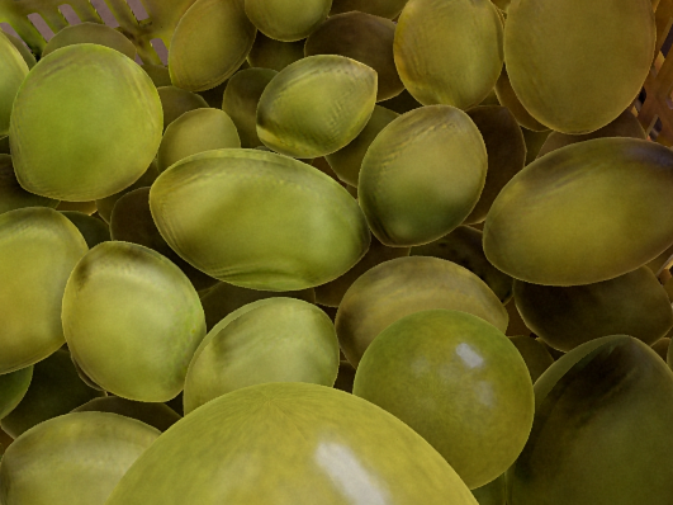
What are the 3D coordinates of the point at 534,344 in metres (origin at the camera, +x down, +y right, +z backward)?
(0.037, 0.079, -0.273)

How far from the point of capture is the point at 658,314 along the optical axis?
25.9 centimetres

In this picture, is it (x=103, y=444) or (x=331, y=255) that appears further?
(x=331, y=255)

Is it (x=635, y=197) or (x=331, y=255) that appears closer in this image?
(x=635, y=197)

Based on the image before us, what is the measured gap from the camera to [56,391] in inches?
12.17

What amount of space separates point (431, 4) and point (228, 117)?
10.0cm

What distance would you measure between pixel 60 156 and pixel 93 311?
67 mm

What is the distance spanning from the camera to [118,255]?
238 mm

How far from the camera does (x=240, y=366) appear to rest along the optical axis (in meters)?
0.22

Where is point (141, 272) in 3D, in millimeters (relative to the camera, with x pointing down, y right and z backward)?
(7, -67, -236)

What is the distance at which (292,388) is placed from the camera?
67mm

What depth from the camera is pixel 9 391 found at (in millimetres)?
284

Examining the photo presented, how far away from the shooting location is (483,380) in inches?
7.08

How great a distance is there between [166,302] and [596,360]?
5.71 inches

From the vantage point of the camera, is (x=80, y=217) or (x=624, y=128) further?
(x=80, y=217)

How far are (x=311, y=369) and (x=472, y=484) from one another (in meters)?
0.06

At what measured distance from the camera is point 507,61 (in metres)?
0.26
